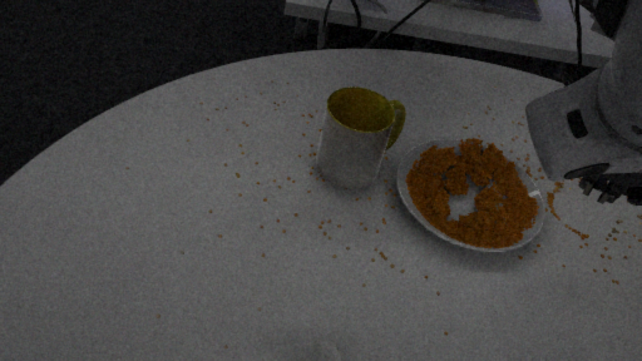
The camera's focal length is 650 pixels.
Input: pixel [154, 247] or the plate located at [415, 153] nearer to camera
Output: pixel [154, 247]
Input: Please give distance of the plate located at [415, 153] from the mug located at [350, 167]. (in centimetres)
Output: 11.7
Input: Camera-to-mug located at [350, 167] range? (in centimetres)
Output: 77.3
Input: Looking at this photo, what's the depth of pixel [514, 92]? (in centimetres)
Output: 101.4
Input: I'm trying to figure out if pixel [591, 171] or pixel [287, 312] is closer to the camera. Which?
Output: pixel [591, 171]
